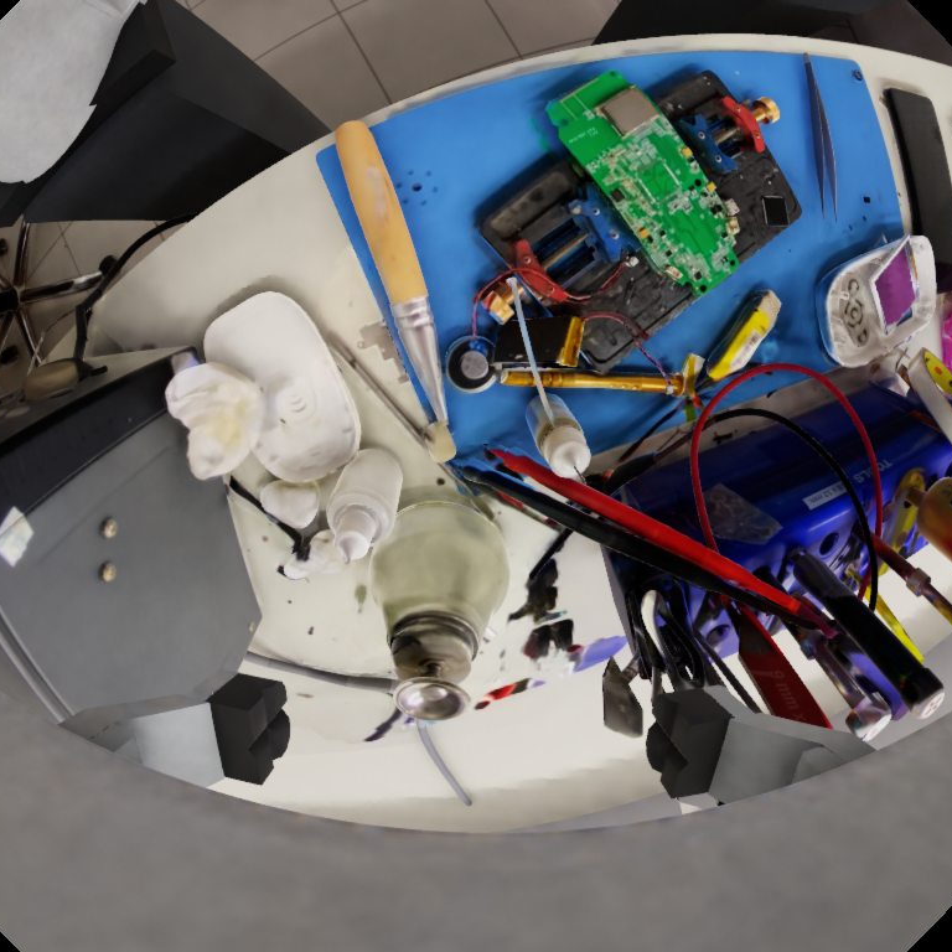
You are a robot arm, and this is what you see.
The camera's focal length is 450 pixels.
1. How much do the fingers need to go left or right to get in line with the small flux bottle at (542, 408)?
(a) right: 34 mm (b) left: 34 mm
a
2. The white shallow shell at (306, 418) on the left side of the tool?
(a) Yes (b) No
a
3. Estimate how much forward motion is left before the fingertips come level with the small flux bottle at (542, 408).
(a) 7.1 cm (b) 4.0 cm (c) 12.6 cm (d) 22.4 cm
c
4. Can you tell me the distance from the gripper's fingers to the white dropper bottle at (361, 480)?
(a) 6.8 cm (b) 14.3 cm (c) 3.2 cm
b
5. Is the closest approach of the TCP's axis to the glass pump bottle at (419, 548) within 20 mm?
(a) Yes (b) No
b
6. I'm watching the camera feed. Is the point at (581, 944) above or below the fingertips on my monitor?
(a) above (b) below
b
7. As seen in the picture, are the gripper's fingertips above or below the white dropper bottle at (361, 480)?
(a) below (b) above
a
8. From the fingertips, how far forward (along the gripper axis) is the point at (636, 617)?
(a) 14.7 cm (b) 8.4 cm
b
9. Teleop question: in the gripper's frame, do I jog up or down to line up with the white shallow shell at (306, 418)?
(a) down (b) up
b
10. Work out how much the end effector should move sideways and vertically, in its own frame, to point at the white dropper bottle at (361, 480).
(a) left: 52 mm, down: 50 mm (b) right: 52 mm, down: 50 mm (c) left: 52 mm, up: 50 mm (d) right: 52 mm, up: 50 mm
c
